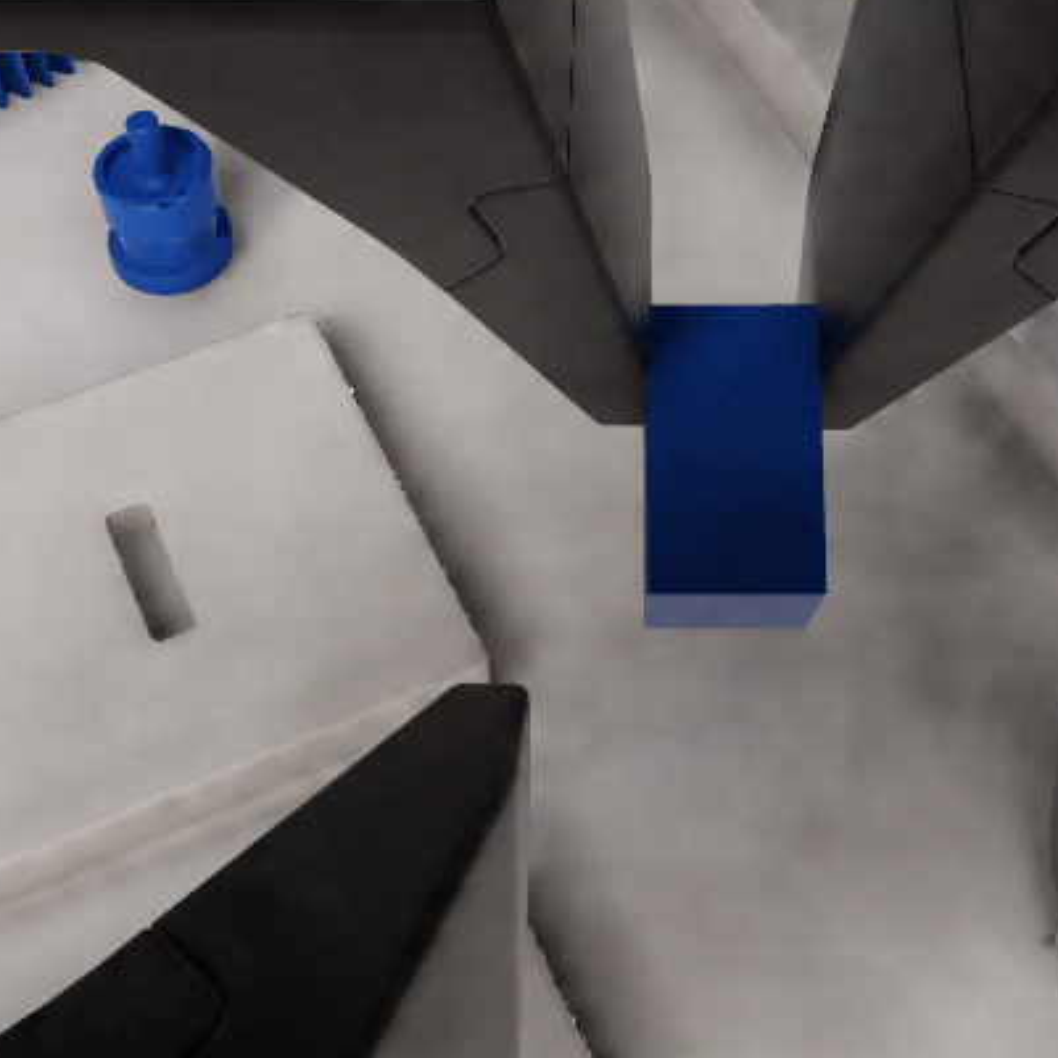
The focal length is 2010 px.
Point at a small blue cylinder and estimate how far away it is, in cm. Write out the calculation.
Pixel: (183, 228)
Edges: (104, 216), (218, 187)
Apparent span = √((218 − 104)² + (216 − 187)²) = 118 px
True span ≈ 1.3 cm
Depth = focal length × true span ÷ apparent span = 2010 × 1.3 ÷ 118 = 22.1 cm
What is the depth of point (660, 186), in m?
0.244
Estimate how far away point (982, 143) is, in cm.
10.5
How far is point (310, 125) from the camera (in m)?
0.098
